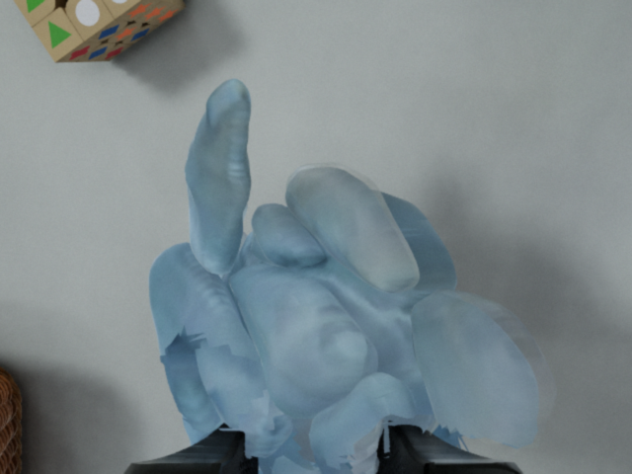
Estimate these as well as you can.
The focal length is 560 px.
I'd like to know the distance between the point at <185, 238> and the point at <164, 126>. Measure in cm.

6.8 cm

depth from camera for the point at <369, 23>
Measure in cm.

29.8 cm

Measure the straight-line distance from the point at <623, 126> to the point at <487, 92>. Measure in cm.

7.3 cm

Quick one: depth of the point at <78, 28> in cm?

26.1 cm

